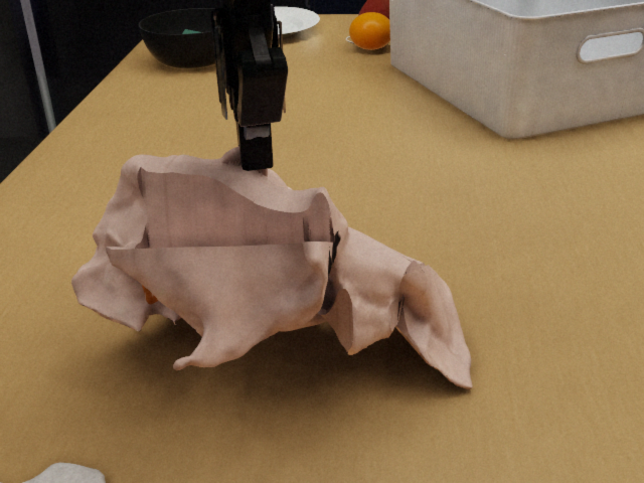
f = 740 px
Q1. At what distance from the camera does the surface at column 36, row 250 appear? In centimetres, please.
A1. 75.3

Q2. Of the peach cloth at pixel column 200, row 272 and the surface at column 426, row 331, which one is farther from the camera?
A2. surface at column 426, row 331

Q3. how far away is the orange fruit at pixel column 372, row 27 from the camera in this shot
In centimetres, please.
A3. 126.6

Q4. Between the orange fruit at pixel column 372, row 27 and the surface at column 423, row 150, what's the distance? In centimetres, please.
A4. 41.4

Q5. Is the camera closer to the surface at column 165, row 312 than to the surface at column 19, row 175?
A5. yes

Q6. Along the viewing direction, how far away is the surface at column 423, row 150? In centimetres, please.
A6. 93.8

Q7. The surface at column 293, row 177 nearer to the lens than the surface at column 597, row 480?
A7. no

